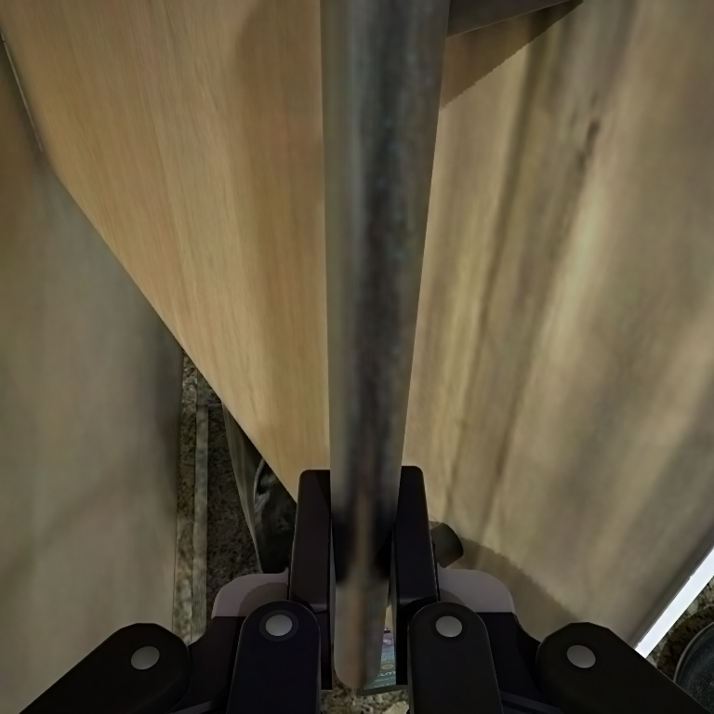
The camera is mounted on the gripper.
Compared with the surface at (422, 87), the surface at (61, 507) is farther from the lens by 35.4 cm.
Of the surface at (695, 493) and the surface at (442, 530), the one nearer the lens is the surface at (695, 493).
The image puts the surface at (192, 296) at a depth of 27.8 cm.
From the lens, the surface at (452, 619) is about 10.9 cm away.
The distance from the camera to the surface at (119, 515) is 55.6 cm.
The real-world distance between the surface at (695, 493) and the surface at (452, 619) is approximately 3.9 cm.
